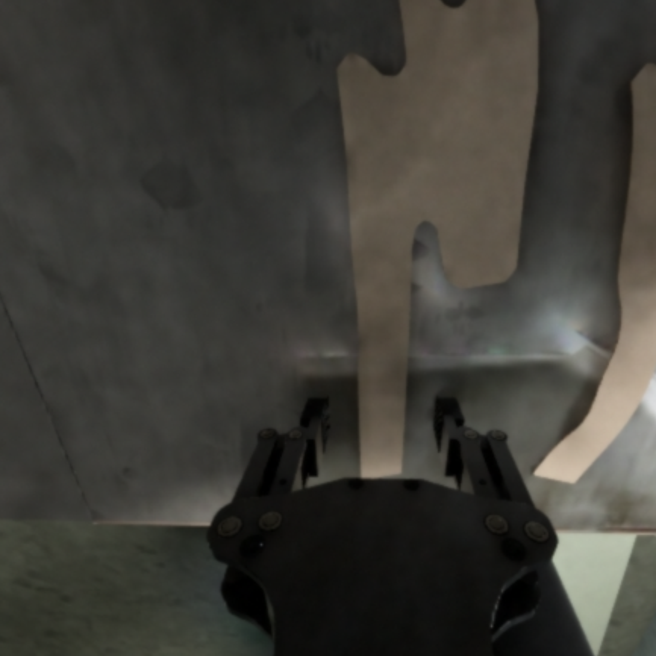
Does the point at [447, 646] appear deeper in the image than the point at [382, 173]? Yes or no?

No

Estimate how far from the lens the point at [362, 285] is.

16.5 cm

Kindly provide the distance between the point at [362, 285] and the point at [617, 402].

14.0 cm

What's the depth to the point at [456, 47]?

13.1 cm

